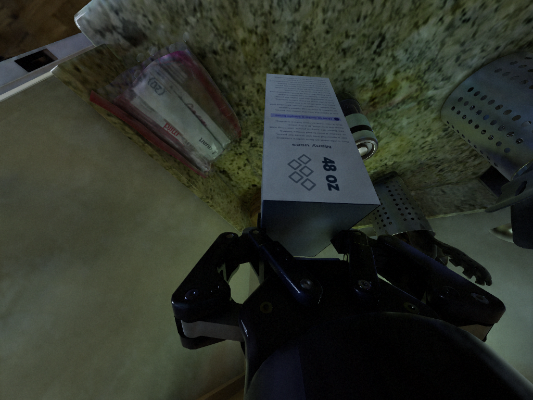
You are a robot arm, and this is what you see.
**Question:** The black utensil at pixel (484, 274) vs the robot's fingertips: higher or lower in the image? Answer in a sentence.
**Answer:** The black utensil at pixel (484, 274) is lower in the image.

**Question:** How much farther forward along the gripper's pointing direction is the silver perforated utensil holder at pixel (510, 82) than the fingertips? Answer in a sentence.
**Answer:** Looking down the gripper's axis, the fingertips are behind the silver perforated utensil holder at pixel (510, 82) by 12.4 cm.

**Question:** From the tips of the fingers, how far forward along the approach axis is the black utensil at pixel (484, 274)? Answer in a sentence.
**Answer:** Measured along the approach axis, the fingertips are short of the black utensil at pixel (484, 274) by 7.9 cm.

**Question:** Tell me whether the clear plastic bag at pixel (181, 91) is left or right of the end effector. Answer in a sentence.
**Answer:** To line up with the clear plastic bag at pixel (181, 91), the gripper must shift left.

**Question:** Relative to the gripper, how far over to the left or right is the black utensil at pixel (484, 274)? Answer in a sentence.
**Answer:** The arm's lateral step to align the jaws with the black utensil at pixel (484, 274) is 36.4 cm to the right.

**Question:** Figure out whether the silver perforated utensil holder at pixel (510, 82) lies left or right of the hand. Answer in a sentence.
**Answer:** Measured against the claw, the silver perforated utensil holder at pixel (510, 82) lies right.

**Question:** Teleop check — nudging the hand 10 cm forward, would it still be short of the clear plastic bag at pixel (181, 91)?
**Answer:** Yes

